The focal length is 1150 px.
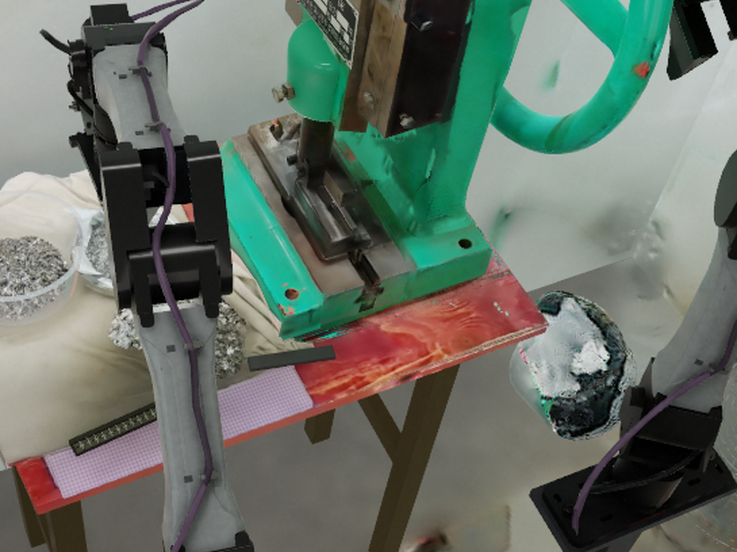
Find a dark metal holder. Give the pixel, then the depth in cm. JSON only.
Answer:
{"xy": [338, 234], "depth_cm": 123.0}

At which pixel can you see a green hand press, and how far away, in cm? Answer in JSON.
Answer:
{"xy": [399, 6], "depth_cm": 98.6}

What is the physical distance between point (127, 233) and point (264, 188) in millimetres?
437

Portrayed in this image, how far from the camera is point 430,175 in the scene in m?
1.236

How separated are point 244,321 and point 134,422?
17.1 centimetres

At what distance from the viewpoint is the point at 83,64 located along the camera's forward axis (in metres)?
1.041

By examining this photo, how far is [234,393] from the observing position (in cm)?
119.0

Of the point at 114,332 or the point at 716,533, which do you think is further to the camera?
the point at 716,533

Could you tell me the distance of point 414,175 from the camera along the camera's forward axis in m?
1.262

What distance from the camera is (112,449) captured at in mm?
1131

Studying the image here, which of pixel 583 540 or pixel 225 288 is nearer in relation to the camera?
pixel 225 288

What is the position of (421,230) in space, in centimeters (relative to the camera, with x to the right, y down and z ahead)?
(5.9, -5.1, 129.2)

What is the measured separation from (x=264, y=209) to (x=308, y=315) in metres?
0.141

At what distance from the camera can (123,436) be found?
1.142 metres

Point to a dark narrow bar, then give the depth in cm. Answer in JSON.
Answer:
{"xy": [135, 421], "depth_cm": 114.9}

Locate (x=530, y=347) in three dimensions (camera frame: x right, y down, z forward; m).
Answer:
(0.245, 0.107, 1.736)

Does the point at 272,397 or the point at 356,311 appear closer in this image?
the point at 272,397

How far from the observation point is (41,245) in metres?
1.250

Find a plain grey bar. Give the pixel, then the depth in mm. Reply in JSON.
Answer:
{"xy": [310, 357], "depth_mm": 1227}

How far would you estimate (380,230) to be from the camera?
1.282m

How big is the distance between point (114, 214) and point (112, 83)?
0.160m

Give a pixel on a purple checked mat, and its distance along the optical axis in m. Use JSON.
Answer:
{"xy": [66, 468], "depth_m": 1.111}
